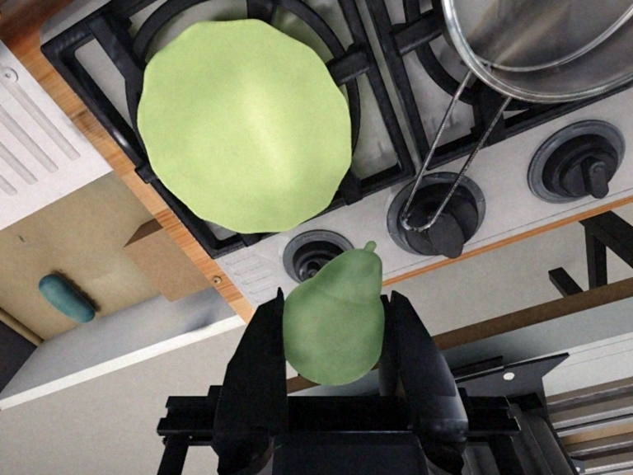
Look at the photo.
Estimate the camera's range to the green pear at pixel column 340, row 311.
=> 0.116 m
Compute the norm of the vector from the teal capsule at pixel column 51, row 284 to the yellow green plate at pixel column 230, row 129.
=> 0.328 m
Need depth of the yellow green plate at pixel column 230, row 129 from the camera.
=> 0.168 m
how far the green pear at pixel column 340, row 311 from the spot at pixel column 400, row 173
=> 0.102 m
